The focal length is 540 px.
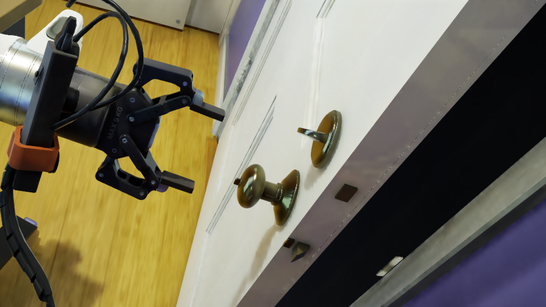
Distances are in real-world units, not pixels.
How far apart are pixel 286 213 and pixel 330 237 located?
5.8 centimetres

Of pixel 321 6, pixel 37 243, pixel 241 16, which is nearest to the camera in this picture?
pixel 321 6

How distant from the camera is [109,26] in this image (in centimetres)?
200.9

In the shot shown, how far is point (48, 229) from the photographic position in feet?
4.767

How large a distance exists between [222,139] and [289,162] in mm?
1020

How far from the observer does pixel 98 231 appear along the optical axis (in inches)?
59.09

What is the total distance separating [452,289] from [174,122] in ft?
4.715

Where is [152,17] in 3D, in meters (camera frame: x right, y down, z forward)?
(-0.463, -0.525, 2.069)

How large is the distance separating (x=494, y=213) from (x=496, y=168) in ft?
0.379

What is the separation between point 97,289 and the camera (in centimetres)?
140.3

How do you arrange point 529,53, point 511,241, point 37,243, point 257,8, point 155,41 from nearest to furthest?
point 511,241, point 529,53, point 37,243, point 257,8, point 155,41

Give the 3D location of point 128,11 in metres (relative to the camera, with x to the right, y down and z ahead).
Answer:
(-0.549, -0.541, 2.046)

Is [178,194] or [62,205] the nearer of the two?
[62,205]

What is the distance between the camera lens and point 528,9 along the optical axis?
1.148ft

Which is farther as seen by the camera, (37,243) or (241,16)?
(241,16)

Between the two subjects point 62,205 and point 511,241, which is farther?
point 62,205

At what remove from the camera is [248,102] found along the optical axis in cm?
146.4

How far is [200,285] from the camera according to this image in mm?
1197

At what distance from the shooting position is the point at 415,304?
1.848ft

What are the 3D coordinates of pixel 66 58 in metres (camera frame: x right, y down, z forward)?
(-0.171, -0.079, 0.444)

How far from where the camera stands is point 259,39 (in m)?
1.526

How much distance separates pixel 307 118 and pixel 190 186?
184 mm

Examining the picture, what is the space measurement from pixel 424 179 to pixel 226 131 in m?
1.059
